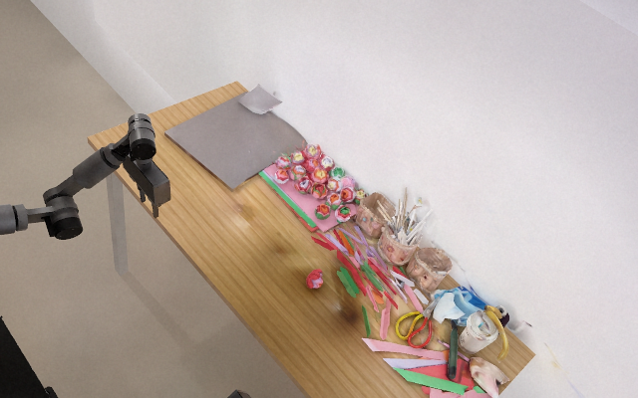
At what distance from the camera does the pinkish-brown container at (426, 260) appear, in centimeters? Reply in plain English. Its depth is about 179 cm.
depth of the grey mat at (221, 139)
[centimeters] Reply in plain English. It's roughly 197 cm from the lens.
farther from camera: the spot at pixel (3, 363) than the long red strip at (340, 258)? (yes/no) No
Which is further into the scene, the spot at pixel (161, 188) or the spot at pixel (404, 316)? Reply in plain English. The spot at pixel (404, 316).
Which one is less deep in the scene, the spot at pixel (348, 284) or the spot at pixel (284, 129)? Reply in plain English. the spot at pixel (348, 284)
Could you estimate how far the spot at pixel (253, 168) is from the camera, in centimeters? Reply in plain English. Roughly 191 cm.
